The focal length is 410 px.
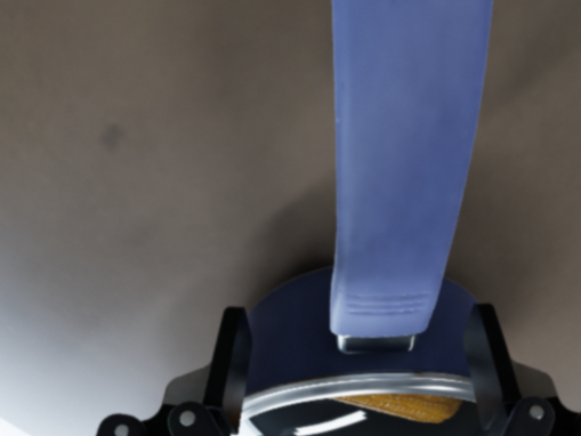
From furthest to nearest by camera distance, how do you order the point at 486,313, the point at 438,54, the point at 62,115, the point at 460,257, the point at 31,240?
the point at 31,240 → the point at 460,257 → the point at 62,115 → the point at 486,313 → the point at 438,54

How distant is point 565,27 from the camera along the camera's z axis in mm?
135

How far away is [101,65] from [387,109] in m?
0.151

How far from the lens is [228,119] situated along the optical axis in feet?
0.590

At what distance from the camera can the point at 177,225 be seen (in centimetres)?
21.9

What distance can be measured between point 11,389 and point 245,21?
19.85 inches

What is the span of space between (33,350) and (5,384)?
14.8cm

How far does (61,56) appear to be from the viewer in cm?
16.6

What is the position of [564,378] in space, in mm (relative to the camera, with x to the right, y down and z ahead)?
(238, 144, 289)

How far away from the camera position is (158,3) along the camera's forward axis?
0.494ft

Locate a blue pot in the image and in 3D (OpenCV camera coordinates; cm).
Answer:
(380, 325), at (3.1, 3.8, 13.8)

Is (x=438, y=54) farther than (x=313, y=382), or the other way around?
(x=313, y=382)

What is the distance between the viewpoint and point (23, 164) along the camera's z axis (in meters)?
0.205

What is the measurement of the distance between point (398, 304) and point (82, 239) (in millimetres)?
197

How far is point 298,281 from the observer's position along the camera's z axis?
0.215m

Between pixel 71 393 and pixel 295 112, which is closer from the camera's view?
pixel 295 112

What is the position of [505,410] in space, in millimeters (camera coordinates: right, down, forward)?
(57, 53, 94)

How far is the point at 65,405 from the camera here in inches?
15.68
